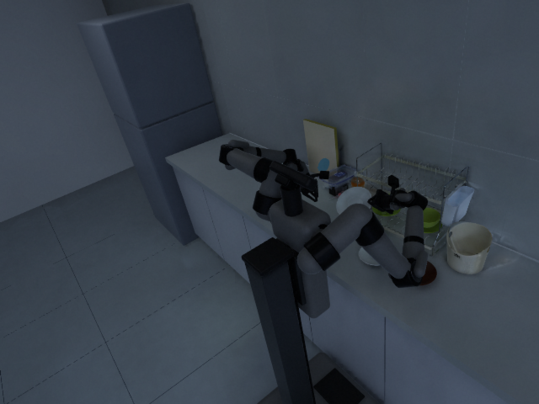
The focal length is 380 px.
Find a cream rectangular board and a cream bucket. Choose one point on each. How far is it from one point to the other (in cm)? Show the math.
Cream rectangular board: at (325, 145), depth ≈ 205.7 cm
Cream bucket: at (475, 247), depth ≈ 148.5 cm
Offset in the image plane ≈ 70.6 cm
Depth offset = 205.7 − 148.5 = 57.2 cm
Straight-line distance = √(offset in the image plane² + depth offset²) = √(70.6² + 57.2²) = 90.9 cm
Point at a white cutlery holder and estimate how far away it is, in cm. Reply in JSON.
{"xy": [460, 199], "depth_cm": 153.1}
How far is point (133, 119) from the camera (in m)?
2.682
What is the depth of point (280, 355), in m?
1.322
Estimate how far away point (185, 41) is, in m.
2.647
